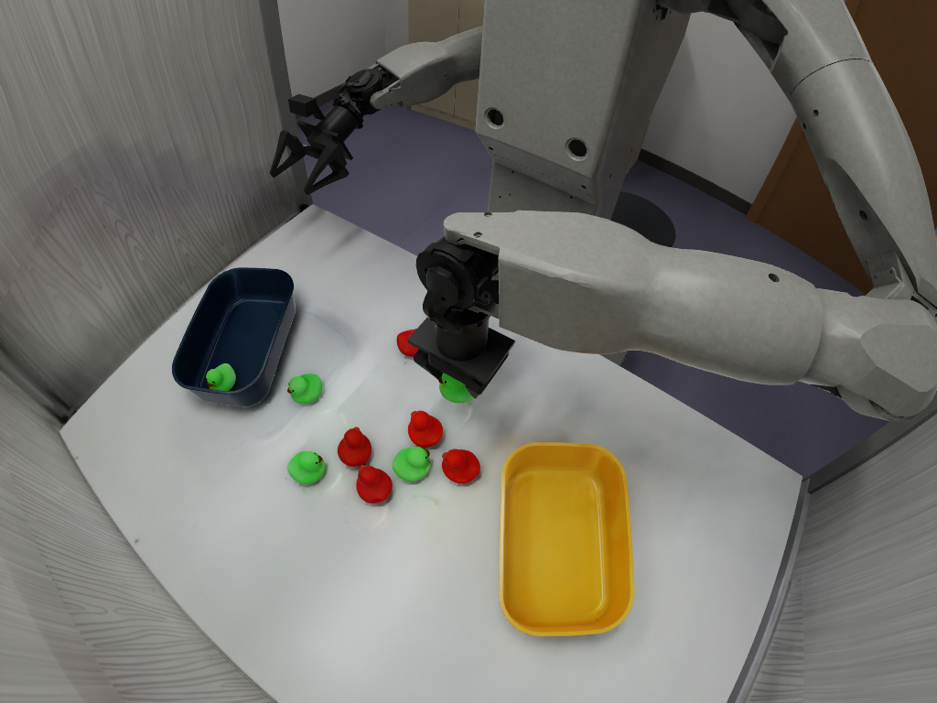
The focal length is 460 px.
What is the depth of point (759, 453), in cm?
64.3
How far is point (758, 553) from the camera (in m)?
0.548
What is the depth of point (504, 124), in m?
0.551
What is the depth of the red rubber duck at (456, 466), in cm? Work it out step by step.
Real span ≈ 5.1 cm
Edges: (442, 466), (480, 466)
Span in the image = 480 − 442 = 38 px
Depth = focal length × real span / span in the image = 460 × 5.1 / 38 = 61.7 cm
